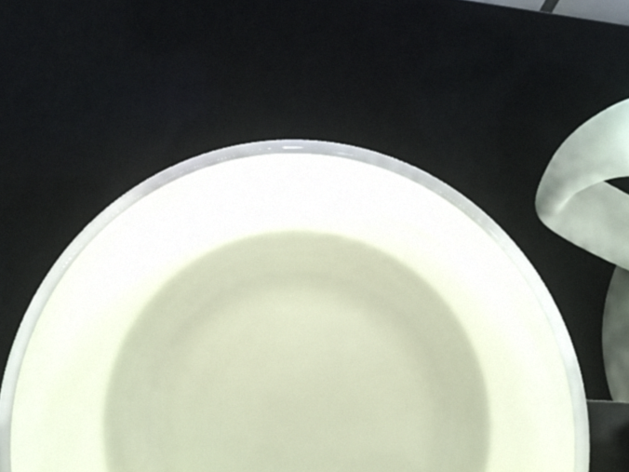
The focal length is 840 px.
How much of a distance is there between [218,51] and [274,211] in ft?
0.227

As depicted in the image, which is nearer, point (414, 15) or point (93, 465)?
point (93, 465)

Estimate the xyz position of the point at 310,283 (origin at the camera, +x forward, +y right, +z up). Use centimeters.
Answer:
(20.3, -0.1, -1.2)

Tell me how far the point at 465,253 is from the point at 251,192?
3.9 cm

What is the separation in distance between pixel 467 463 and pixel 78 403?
0.088m

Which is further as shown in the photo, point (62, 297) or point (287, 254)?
point (287, 254)

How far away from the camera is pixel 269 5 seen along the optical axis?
0.735 ft

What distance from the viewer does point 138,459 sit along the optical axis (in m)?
0.192

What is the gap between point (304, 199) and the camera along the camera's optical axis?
0.159m

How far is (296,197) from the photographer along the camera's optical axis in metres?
0.158

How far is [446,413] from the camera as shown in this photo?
7.75 inches

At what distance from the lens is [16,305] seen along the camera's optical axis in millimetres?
207

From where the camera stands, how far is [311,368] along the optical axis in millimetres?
200

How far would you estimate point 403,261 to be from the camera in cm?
19.1

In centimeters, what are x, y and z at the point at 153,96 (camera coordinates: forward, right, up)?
(21.9, -4.2, 3.7)

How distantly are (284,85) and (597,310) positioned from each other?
0.098 m

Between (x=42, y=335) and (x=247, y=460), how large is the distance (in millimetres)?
85

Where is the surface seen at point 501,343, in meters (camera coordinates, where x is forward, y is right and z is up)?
(0.158, 0.035, -0.020)

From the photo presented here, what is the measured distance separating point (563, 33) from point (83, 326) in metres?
0.148

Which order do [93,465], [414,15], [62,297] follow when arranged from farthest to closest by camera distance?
[414,15]
[93,465]
[62,297]

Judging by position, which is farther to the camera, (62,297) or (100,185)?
(100,185)

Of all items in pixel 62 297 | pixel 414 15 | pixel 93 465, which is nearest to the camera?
pixel 62 297

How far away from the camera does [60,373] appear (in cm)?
14.2
